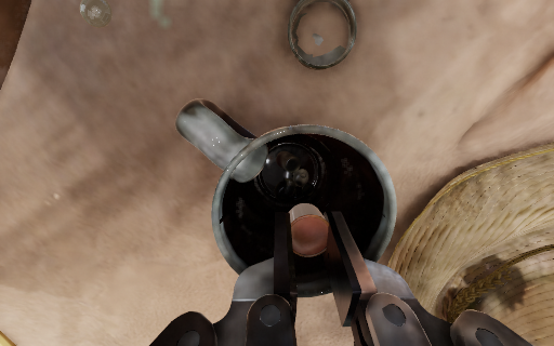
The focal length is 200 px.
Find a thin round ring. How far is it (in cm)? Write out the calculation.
Location: (332, 57)
Edges: (287, 35), (355, 35)
Size in pixels = 355 - 287 = 68 px
Actual size ≈ 4.6 cm
Depth = focal length × actual size / size in pixels = 200 × 4.6 / 68 = 13.5 cm
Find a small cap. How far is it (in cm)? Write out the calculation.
Location: (305, 221)
Edges: (307, 203), (312, 256)
Size in pixels = √((312 - 307)² + (256 - 203)²) = 53 px
Actual size ≈ 2.4 cm
Depth = focal length × actual size / size in pixels = 200 × 2.4 / 53 = 9.1 cm
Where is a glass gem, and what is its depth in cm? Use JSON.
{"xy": [88, 9], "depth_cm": 12.8}
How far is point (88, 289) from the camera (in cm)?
18.6
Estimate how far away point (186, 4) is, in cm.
13.3
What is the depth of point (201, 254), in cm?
18.0
